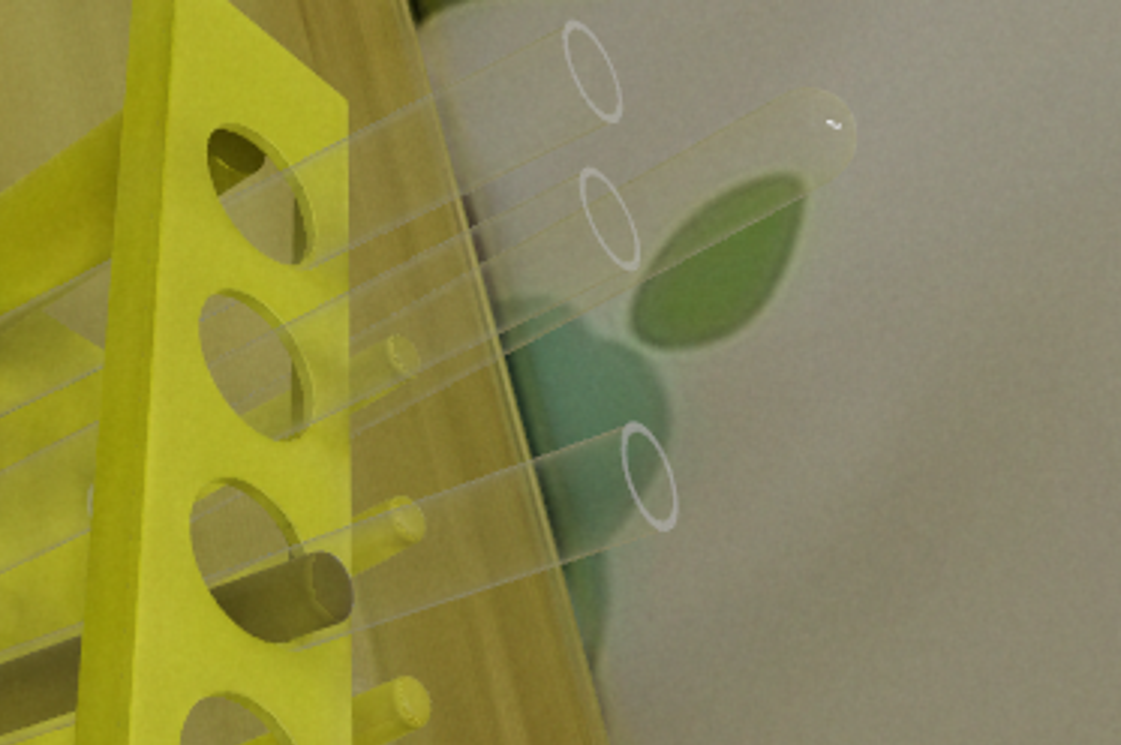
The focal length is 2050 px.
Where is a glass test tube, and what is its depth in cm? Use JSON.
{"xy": [599, 515], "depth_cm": 23.5}
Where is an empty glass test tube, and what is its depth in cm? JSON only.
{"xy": [413, 331], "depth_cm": 26.6}
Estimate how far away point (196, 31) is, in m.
0.302
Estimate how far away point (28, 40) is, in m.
0.423
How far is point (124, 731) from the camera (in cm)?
23.3
